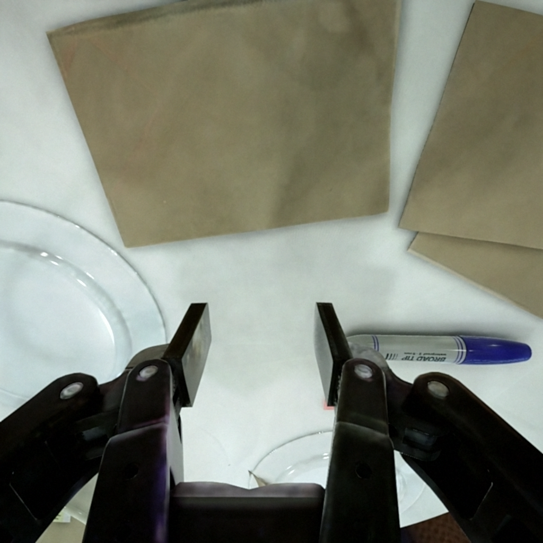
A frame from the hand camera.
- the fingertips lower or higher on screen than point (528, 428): higher
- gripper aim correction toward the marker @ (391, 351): right 9 centimeters / down 6 centimeters
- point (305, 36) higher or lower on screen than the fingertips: higher
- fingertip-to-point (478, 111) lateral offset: right 11 centimeters
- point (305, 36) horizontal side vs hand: right
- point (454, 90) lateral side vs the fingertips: right
